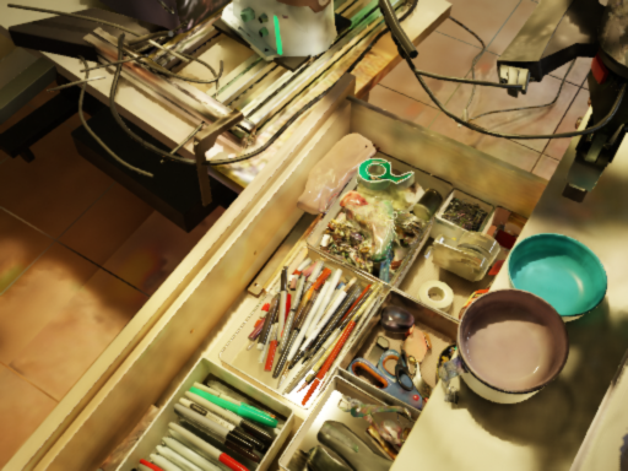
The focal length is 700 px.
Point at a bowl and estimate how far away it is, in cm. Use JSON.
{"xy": [510, 348], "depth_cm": 77.3}
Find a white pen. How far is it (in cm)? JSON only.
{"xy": [290, 367], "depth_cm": 96.4}
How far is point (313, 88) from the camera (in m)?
1.278
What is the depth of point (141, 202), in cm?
210.7
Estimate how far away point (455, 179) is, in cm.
113.8
